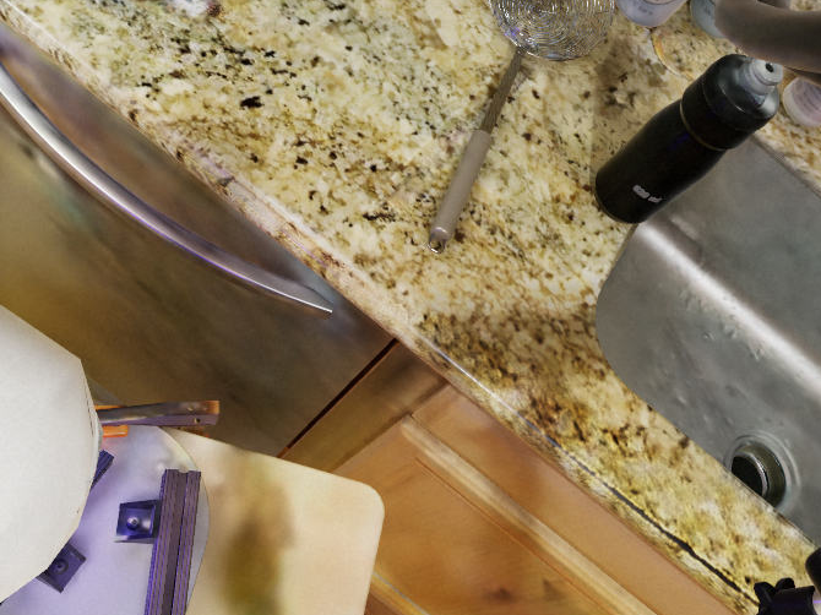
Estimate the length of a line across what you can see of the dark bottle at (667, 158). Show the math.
Real size ~ 7.0 cm
Opposite edges: (641, 127), (692, 186)
Apparent size = sqrt((692 - 641)**2 + (186 - 127)**2) = 78 px
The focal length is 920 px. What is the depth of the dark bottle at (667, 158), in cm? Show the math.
Depth = focal length * real size / apparent size = 920 * 7.0 / 78 = 82.6 cm
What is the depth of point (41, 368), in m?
0.28
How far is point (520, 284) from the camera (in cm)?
82.8
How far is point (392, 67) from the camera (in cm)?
86.6
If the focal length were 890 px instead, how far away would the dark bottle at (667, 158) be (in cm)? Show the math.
Depth = focal length * real size / apparent size = 890 * 7.0 / 78 = 79.9 cm
